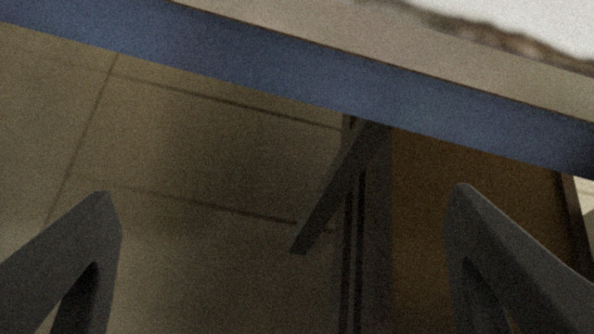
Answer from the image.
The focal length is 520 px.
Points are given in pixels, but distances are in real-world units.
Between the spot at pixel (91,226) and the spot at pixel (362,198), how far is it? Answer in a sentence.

A straight line from the spot at pixel (362,198) to the spot at pixel (91,226) would be 91.1cm long.

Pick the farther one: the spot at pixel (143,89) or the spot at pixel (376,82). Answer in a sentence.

Measured from the camera, the farther of the spot at pixel (143,89) and the spot at pixel (376,82) is the spot at pixel (143,89).

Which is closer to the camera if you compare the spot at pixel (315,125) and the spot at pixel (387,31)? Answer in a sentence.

Of the spot at pixel (315,125) and the spot at pixel (387,31), the camera is closer to the spot at pixel (387,31).

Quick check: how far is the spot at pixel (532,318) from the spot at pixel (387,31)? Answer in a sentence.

Going straight from the spot at pixel (532,318) to the spot at pixel (387,31) covers 11.5cm.

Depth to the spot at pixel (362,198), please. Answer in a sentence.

The distance from the camera to the spot at pixel (362,198) comes out to 99.6cm.

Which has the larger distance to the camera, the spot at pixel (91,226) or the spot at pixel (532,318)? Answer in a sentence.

Out of the spot at pixel (91,226) and the spot at pixel (532,318), the one further from the camera is the spot at pixel (91,226).

